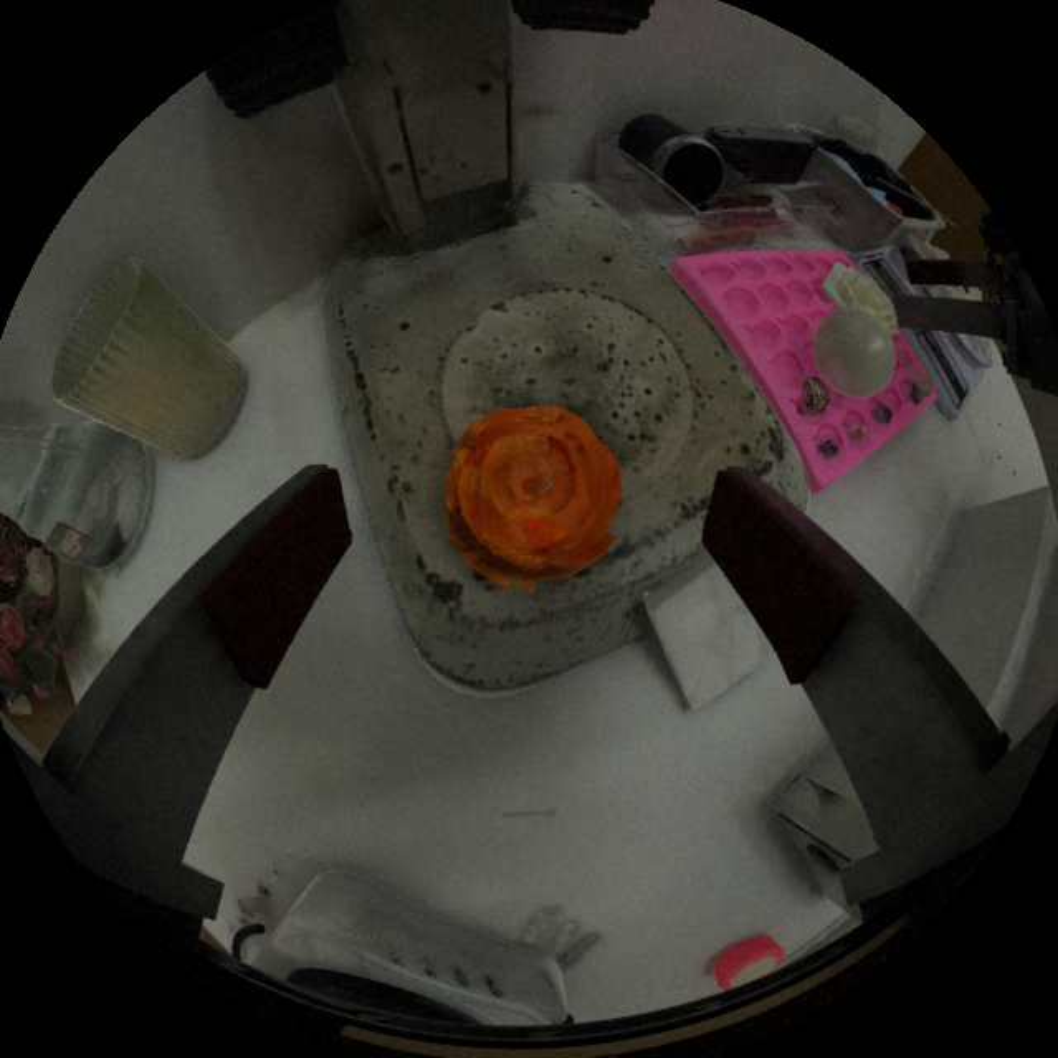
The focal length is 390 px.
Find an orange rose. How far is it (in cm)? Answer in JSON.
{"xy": [496, 549], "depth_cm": 11.1}
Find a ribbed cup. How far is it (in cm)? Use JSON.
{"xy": [174, 397], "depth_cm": 10.9}
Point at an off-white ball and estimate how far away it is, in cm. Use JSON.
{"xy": [847, 367], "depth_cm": 12.5}
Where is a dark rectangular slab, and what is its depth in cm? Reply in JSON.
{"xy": [728, 154], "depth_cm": 13.1}
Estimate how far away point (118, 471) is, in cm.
11.7
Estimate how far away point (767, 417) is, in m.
0.135
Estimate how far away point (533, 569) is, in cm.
11.2
